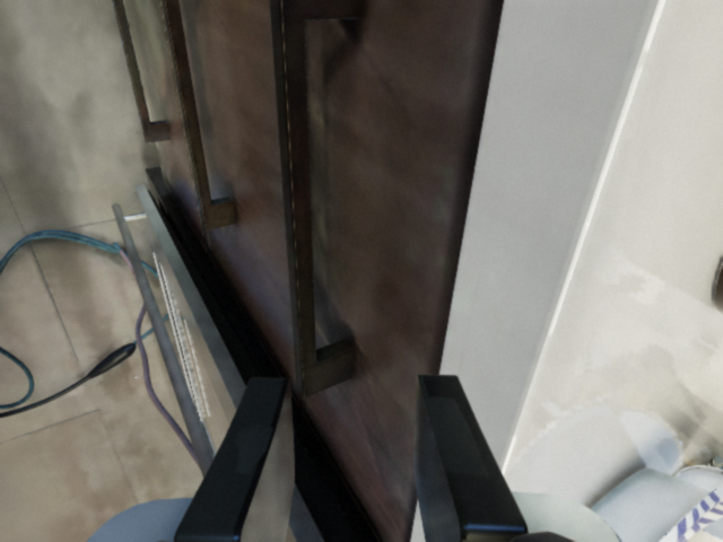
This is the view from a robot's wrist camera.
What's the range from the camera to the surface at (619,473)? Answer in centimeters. 26.3 centimeters
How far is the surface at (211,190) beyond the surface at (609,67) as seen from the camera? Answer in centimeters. 39.7 centimeters
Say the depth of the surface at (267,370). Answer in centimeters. 46.0 centimeters
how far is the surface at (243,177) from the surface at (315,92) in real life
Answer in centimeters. 16.7 centimeters
